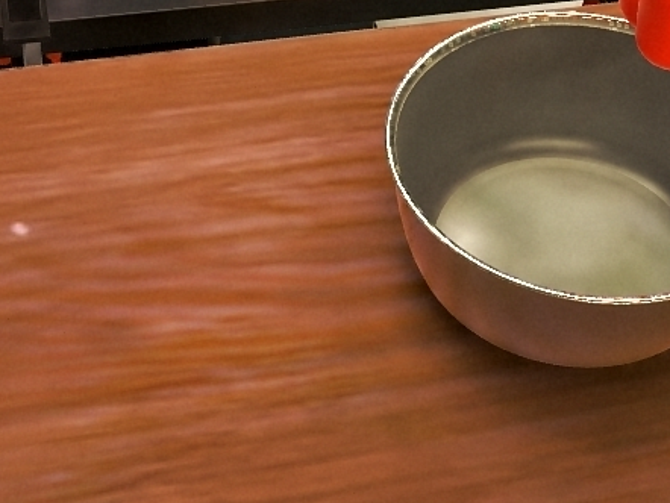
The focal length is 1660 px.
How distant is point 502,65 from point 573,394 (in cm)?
11.0

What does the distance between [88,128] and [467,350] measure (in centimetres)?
14.8

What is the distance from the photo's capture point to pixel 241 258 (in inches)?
20.06

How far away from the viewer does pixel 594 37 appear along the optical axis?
0.520m

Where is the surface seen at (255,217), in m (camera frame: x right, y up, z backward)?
(-0.025, 0.011, -0.521)

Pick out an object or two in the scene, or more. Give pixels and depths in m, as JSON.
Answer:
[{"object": "silver metal bowl", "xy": [535, 196], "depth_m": 0.530}]

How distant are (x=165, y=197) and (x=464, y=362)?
0.110 metres

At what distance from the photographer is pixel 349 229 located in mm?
519

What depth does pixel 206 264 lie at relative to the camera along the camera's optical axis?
507 mm

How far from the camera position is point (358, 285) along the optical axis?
504 mm

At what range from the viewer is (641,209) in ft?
1.733

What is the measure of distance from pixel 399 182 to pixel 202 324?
0.247 feet

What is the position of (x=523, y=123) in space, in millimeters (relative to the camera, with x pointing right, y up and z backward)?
(61, 42, -538)

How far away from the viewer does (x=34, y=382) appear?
1.561 feet

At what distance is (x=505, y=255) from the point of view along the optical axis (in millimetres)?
512
